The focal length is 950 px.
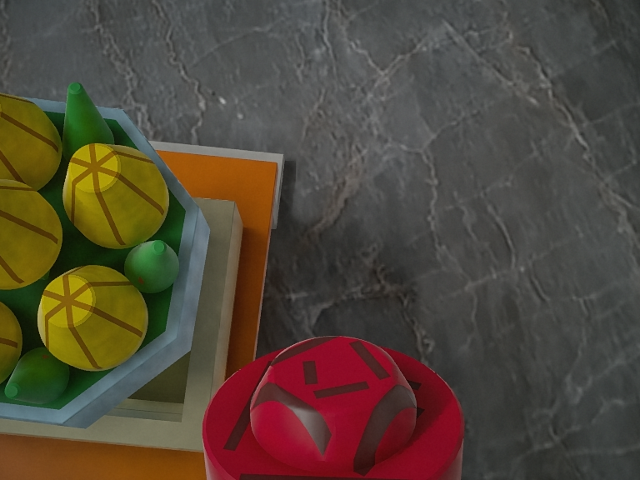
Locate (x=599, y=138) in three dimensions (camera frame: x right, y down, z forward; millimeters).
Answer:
(78, -28, 264)

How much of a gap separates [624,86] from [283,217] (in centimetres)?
10.4

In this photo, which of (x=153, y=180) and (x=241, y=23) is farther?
(x=241, y=23)

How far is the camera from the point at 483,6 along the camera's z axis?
274 millimetres

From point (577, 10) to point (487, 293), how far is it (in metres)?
0.088

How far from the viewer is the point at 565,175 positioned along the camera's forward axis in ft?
0.858

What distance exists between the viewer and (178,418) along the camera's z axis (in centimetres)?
19.2

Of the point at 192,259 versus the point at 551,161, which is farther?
the point at 551,161

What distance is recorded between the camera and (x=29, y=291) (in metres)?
0.147

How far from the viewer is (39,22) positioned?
0.898 feet

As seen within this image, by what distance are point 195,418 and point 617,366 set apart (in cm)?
12.1

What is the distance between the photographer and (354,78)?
0.882 feet

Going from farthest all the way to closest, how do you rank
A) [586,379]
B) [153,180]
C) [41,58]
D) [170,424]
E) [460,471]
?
[41,58] → [586,379] → [170,424] → [153,180] → [460,471]

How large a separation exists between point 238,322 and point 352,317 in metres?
0.051

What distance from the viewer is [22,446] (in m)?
0.203

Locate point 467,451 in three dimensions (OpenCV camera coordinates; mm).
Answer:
(38, 54, 244)

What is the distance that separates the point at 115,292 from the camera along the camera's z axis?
13.4 centimetres

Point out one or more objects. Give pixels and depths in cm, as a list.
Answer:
- tulips (122, 256): 14.8 cm
